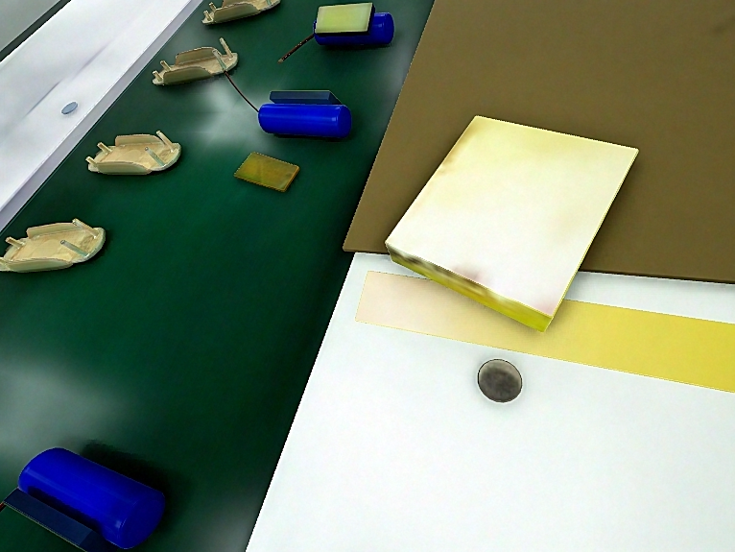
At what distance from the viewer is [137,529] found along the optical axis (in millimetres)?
130

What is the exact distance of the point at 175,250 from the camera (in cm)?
21.8

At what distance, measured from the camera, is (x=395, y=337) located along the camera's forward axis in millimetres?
142

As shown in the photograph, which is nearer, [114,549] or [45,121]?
[114,549]

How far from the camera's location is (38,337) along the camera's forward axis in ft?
0.699

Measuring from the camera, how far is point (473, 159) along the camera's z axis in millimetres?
152

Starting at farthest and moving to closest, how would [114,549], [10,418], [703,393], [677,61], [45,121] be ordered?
[45,121]
[10,418]
[677,61]
[114,549]
[703,393]

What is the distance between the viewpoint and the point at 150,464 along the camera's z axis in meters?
0.154

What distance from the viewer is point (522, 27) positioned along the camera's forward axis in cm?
21.2

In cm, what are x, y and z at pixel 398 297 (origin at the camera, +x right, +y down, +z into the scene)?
(1.4, 0.9, 15.0)

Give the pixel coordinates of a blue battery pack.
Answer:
(62,477)

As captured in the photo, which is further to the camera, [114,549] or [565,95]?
[565,95]

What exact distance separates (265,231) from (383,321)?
10.2 cm

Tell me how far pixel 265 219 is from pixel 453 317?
0.437 ft

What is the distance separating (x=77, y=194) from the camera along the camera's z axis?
0.283 metres

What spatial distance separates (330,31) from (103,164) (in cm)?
21.0

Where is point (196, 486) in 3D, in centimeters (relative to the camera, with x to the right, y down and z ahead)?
(-7.4, 9.0, 14.4)

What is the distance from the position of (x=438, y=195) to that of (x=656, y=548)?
133mm
